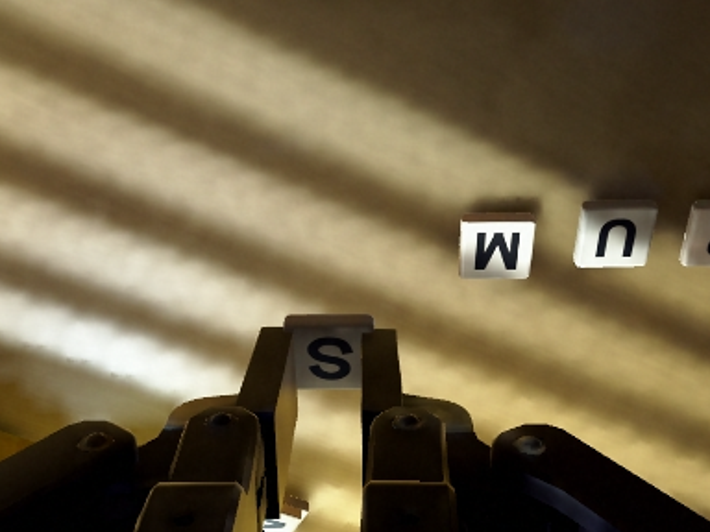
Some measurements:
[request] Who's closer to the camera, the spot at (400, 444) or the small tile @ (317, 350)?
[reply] The spot at (400, 444)
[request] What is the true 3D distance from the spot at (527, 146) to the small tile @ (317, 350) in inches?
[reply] Roughly 2.9 inches
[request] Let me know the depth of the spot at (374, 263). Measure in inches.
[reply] Roughly 8.5 inches
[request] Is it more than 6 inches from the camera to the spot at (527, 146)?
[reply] Yes
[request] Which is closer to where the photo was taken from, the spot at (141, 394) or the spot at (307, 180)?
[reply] The spot at (307, 180)
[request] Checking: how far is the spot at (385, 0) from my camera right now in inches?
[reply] Roughly 6.9 inches
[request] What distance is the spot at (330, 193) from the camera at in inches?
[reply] Roughly 8.0 inches
